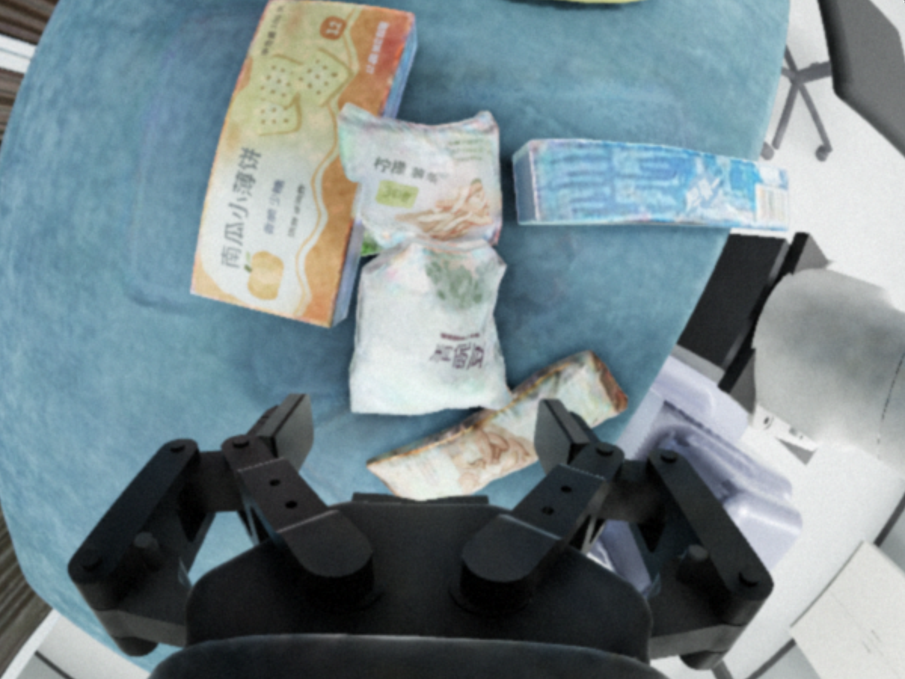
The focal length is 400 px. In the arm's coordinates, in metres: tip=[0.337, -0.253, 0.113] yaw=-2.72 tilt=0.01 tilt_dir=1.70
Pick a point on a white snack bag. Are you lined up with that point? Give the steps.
White snack bag: at (451, 329)
Spot straight below the gripper: (426, 355)
Error right in the picture ≈ 0.014 m
Error up in the picture ≈ 0.016 m
Picture right, in the arm's axes = (cos(yaw), sin(yaw)) = (cos(-2.72), sin(-2.72)) = (-0.912, -0.409)
Picture up, in the arm's axes = (-sin(yaw), cos(yaw)) = (0.409, -0.912)
Move = error right × picture right + error up × picture up = 0.014 × (-0.912, -0.409) + 0.016 × (0.409, -0.912) = (-0.006, -0.020) m
New position = tip + move = (0.337, -0.253) + (-0.006, -0.020) = (0.331, -0.273) m
Distance to move = √((-0.006)² + (-0.020)²) = 0.021 m
Lined up (within 0.02 m)? 0.021 ≥ 0.02, so no
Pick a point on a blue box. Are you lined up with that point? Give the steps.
Blue box: at (754, 199)
Spot straight below the gripper: (426, 355)
Error right in the picture ≈ 0.221 m
Error up in the picture ≈ 0.114 m
Picture right, in the arm's axes = (cos(yaw), sin(yaw)) = (cos(-2.72), sin(-2.72)) = (-0.912, -0.409)
Picture up, in the arm's axes = (-sin(yaw), cos(yaw)) = (0.409, -0.912)
Move = error right × picture right + error up × picture up = 0.221 × (-0.912, -0.409) + 0.114 × (0.409, -0.912) = (-0.155, -0.194) m
New position = tip + move = (0.337, -0.253) + (-0.155, -0.194) = (0.182, -0.447) m
Distance to move = √((-0.155)² + (-0.194)²) = 0.248 m
Lined up (within 0.02 m)? 0.248 ≥ 0.02, so no
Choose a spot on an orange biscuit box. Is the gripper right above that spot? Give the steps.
Orange biscuit box: at (306, 234)
Spot straight below the gripper: (426, 355)
Error right in the picture ≈ -0.070 m
Error up in the picture ≈ 0.067 m
Picture right, in the arm's axes = (cos(yaw), sin(yaw)) = (cos(-2.72), sin(-2.72)) = (-0.912, -0.409)
Picture up, in the arm's axes = (-sin(yaw), cos(yaw)) = (0.409, -0.912)
Move = error right × picture right + error up × picture up = -0.070 × (-0.912, -0.409) + 0.067 × (0.409, -0.912) = (0.091, -0.032) m
New position = tip + move = (0.337, -0.253) + (0.091, -0.032) = (0.428, -0.285) m
Distance to move = √(0.091² + (-0.032)²) = 0.096 m
Lined up (within 0.02 m)? 0.096 ≥ 0.02, so no
